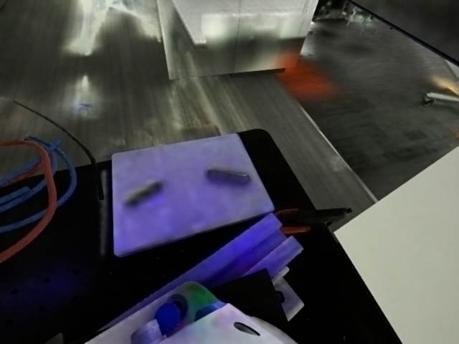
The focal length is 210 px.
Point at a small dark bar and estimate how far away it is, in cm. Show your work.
Location: (225, 176)
Edges: (208, 173), (248, 179)
Size in pixels = √((248 - 208)² + (179 - 173)²) = 40 px
Physical size ≈ 5.6 cm
Depth = focal length × physical size / size in pixels = 210 × 5.6 / 40 = 29.4 cm
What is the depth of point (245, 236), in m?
0.20
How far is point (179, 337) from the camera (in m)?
0.07
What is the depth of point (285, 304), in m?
0.20
